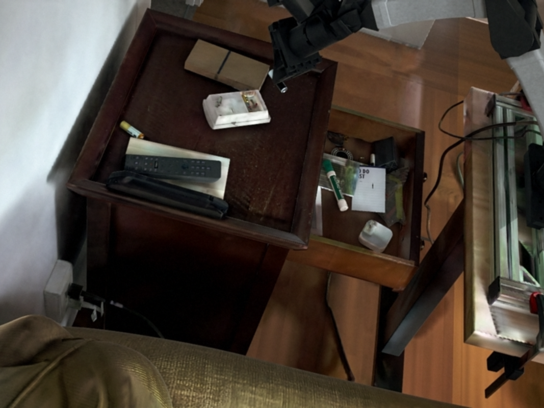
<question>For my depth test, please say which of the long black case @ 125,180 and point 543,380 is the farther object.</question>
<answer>Point 543,380 is further.</answer>
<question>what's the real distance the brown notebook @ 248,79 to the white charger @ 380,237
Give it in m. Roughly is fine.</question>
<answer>My estimate is 0.4 m.</answer>
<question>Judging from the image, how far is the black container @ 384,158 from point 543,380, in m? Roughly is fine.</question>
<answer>Around 0.9 m, point to point.</answer>
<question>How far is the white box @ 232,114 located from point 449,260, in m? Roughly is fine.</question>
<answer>Looks like 0.5 m.</answer>
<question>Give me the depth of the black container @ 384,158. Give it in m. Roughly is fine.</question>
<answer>The camera is 1.6 m from the black container @ 384,158.</answer>
